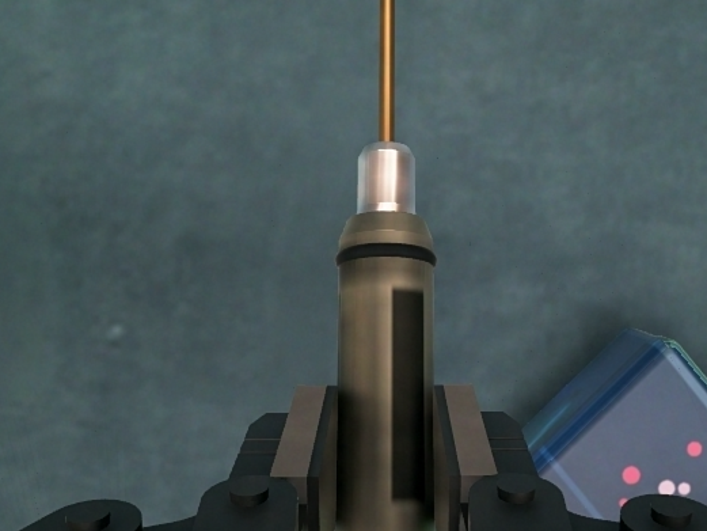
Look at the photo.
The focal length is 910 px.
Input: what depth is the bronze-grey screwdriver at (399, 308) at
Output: I'd say 0.155m.
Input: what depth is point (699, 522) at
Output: I'd say 0.105m.
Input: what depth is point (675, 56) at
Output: I'd say 0.256m.
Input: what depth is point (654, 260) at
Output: I'd say 0.258m.
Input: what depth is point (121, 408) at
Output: I'd say 0.264m.
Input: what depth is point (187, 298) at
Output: I'd say 0.263m.
